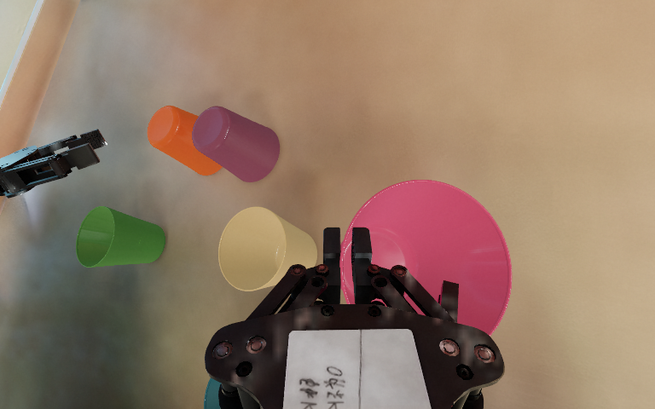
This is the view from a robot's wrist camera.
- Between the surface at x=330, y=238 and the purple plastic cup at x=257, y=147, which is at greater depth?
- The purple plastic cup at x=257, y=147.
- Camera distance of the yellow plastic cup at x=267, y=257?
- 386 mm.
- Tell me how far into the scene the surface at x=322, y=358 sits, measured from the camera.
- 101 mm.
